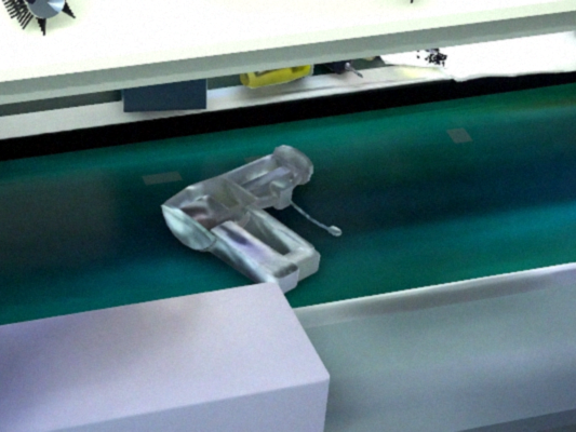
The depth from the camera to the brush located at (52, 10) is 8 feet.
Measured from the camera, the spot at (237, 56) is 8 feet away.
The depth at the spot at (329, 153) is 10 feet.
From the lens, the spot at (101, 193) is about 10 feet away.
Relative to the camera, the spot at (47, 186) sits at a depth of 10 feet.
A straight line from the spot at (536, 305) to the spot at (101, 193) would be 2 feet long.
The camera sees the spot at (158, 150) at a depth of 10 feet.
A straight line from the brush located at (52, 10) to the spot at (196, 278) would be 2 feet long.
